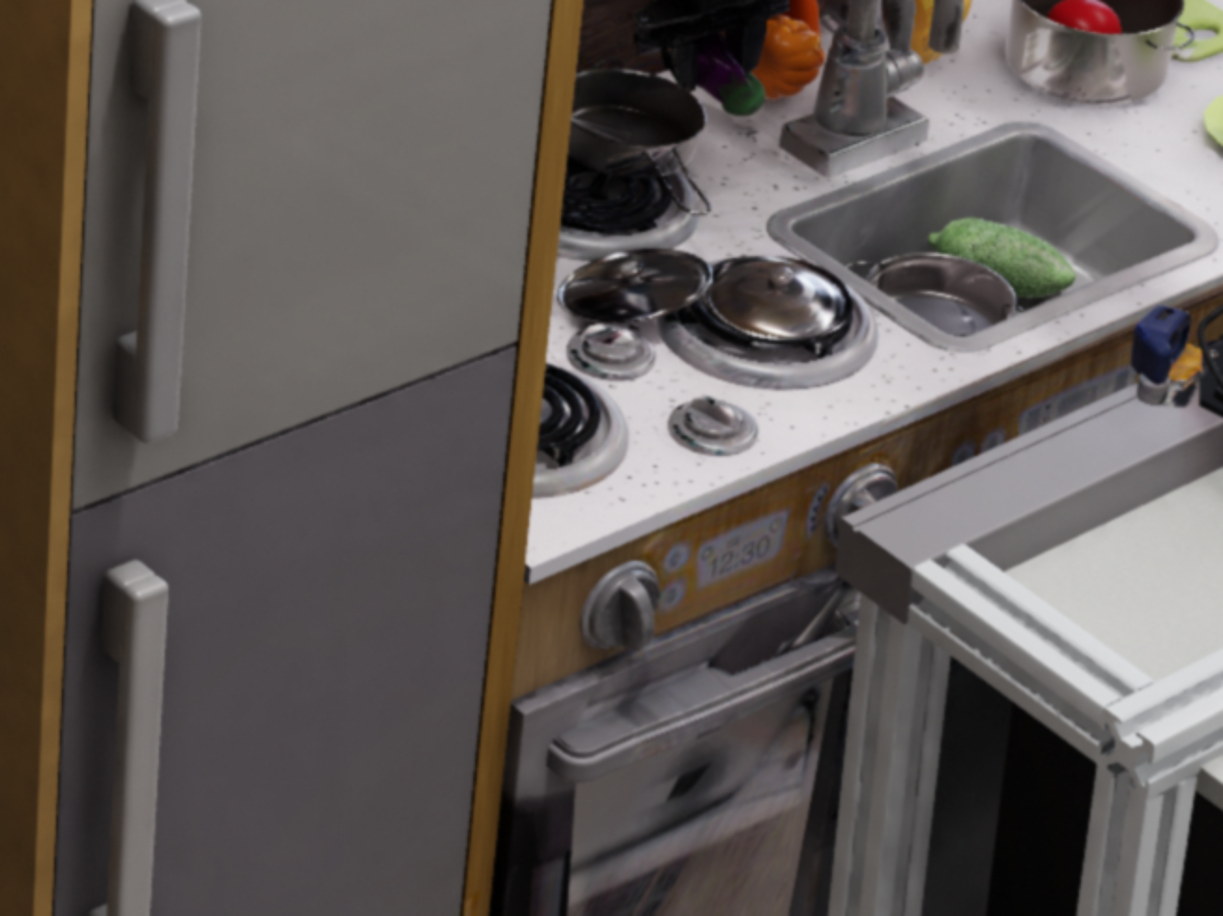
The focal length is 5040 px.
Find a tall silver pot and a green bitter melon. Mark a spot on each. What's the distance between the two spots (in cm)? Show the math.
Tall silver pot: at (1104, 60), depth ≈ 325.7 cm
Green bitter melon: at (1020, 257), depth ≈ 316.9 cm
Gap across the image ≈ 13.9 cm
Depth gap = 325.7 − 316.9 = 8.8 cm
Total distance = √(gap across the image² + depth gap²) = √(13.9² + 8.8²) = 16.5 cm
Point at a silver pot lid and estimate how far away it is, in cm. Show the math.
Location: (776, 311)
Opposite edges: (703, 298), (852, 298)
Span in pixels = 852 − 703 = 149 px
Actual span ≈ 9.0 cm
Distance = focal length × actual span ÷ span in pixels = 5040 × 9.0 ÷ 149 = 304.4 cm
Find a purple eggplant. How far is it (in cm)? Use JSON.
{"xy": [748, 96], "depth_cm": 303.0}
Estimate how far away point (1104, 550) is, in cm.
288.6
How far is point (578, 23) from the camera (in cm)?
258.7
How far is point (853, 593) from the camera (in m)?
2.991
